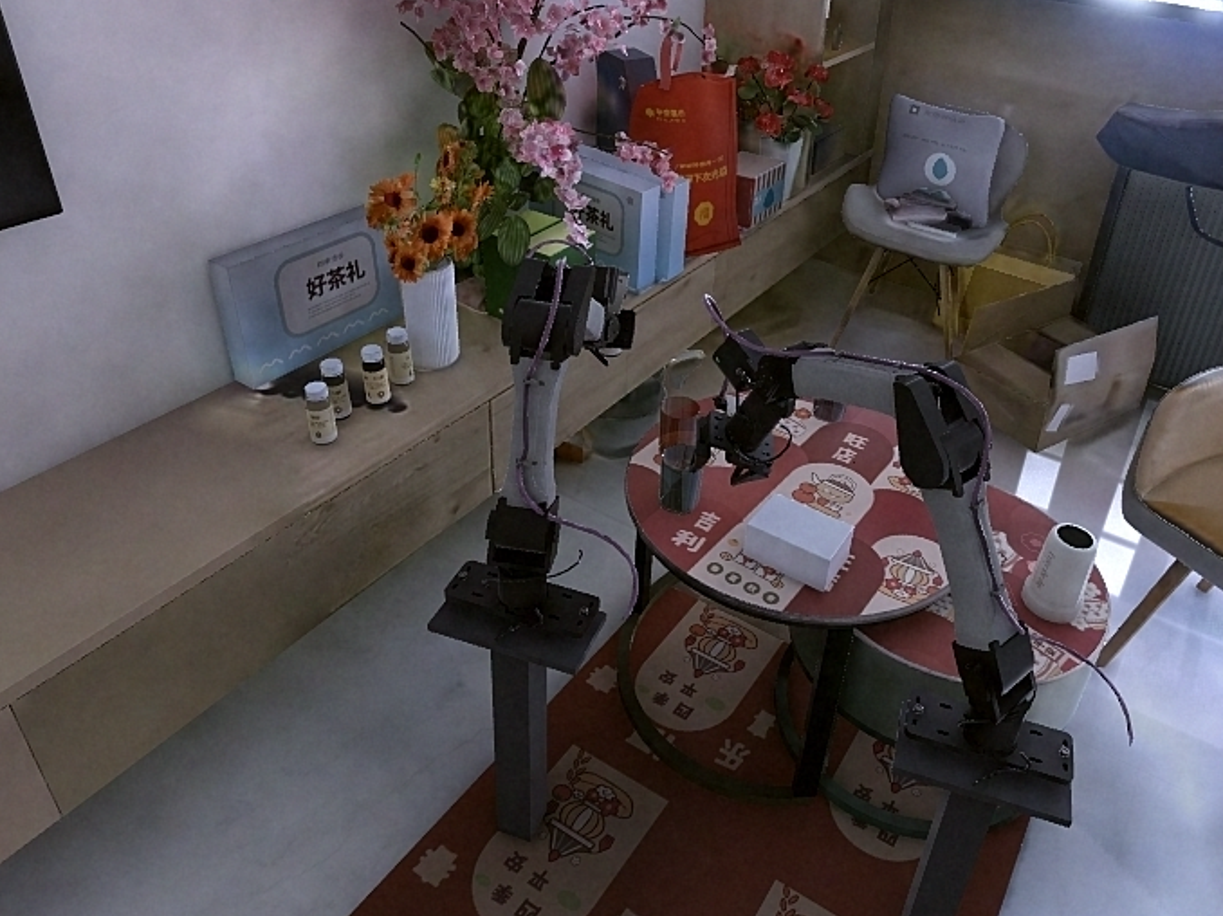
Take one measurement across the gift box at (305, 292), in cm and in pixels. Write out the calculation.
Real size ≈ 24.4 cm
Opposite edges: (283, 232), (327, 353)
Apparent size = √((327 - 283)² + (353 - 232)²) = 129 px
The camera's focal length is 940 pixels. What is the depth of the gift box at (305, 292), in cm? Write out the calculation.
Depth = focal length × real size / apparent size = 940 × 24.4 / 129 = 177.8 cm
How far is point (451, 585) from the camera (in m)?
1.256
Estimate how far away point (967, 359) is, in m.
2.524
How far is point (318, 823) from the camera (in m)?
1.452
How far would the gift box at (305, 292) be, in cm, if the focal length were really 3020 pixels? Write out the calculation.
Depth = focal length × real size / apparent size = 3020 × 24.4 / 129 = 571.2 cm
